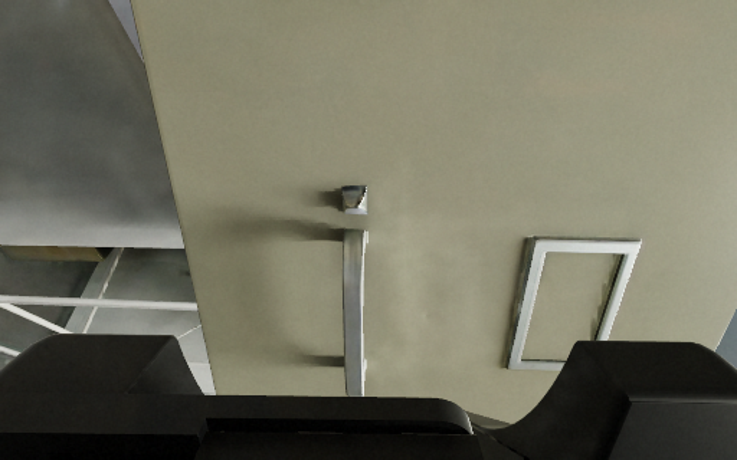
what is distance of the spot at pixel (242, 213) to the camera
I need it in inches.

7.5

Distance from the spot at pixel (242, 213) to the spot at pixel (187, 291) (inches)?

56.4

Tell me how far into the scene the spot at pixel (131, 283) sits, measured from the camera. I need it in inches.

57.8

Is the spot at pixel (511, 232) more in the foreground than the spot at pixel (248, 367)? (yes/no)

yes

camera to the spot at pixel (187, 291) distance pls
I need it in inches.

57.1

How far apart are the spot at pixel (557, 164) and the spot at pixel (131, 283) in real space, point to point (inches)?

65.6

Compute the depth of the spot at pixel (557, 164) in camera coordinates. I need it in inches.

6.9

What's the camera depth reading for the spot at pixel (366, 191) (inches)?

7.1

